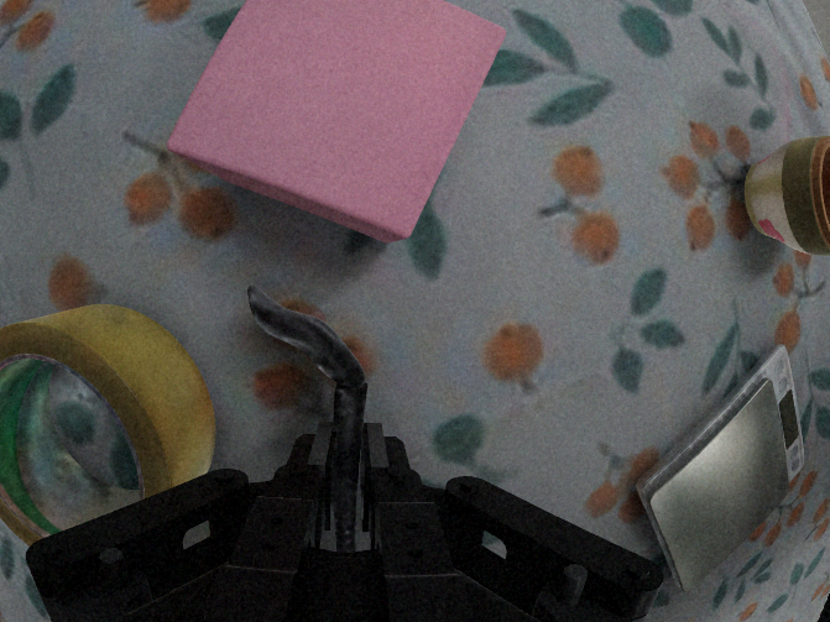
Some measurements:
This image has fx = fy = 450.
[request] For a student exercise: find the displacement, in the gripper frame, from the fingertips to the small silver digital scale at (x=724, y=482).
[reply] Seen from the gripper's frame, the fingertips reach the small silver digital scale by moving 199 millimetres right, 41 millimetres down and 19 millimetres forward.
